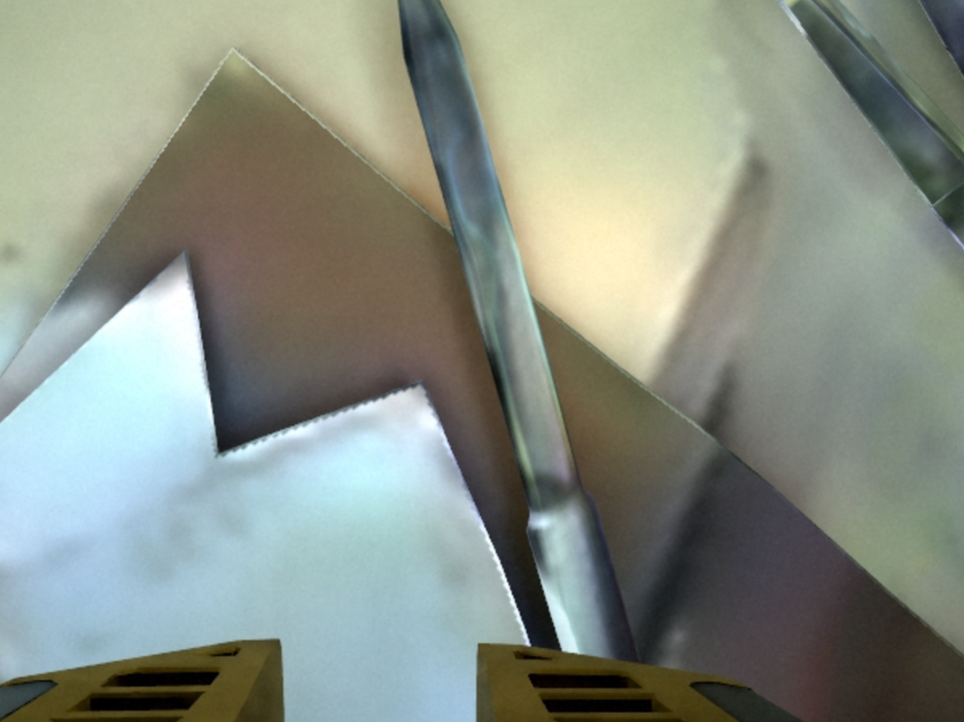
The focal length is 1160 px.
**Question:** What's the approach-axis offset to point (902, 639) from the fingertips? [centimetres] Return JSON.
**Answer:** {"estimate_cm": 3.1}

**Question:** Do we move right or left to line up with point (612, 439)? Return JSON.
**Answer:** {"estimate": "right"}

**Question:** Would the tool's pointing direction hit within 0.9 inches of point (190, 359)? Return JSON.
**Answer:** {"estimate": false}

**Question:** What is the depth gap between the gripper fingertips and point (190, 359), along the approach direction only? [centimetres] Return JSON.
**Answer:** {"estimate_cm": 2.3}

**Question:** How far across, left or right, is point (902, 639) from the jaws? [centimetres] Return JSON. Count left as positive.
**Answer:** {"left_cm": -7.9}

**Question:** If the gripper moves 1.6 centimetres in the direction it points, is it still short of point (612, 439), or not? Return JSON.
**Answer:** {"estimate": true}

